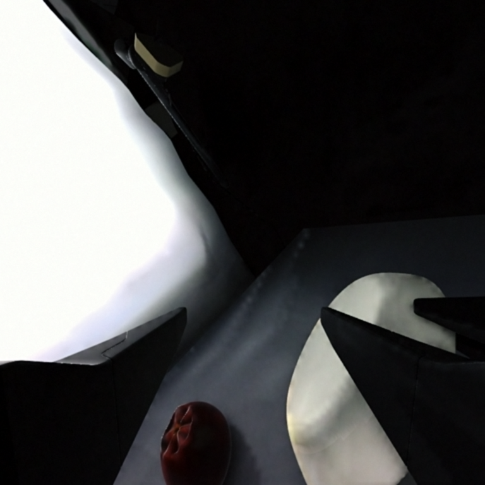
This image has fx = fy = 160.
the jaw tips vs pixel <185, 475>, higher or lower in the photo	higher
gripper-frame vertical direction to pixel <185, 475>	down
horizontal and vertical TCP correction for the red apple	left 5.8 cm and down 16.6 cm
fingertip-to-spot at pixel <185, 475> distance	19.6 cm
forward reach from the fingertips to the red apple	4.9 cm
